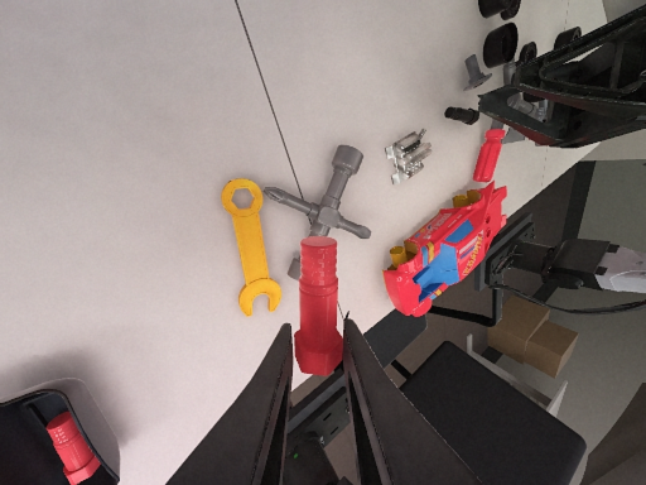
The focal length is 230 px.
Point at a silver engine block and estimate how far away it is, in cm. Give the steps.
Pixel: (404, 164)
Edges: (400, 138), (417, 172)
Size in the image = sqrt((417 - 400)**2 + (172 - 138)**2) = 38 px
True size ~ 4.7 cm
Depth = focal length * true size / size in the image = 230 * 4.7 / 38 = 28.4 cm
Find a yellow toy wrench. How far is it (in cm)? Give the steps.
Pixel: (258, 269)
Edges: (239, 178), (259, 293)
Size in the image = sqrt((259 - 239)**2 + (293 - 178)**2) = 117 px
True size ~ 11.2 cm
Depth = focal length * true size / size in the image = 230 * 11.2 / 117 = 22.0 cm
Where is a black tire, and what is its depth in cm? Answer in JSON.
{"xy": [506, 37], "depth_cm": 31.1}
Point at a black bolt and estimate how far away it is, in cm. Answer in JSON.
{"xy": [467, 115], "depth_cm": 30.9}
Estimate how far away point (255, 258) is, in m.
0.217
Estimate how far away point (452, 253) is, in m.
0.301
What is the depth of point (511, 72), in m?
0.340
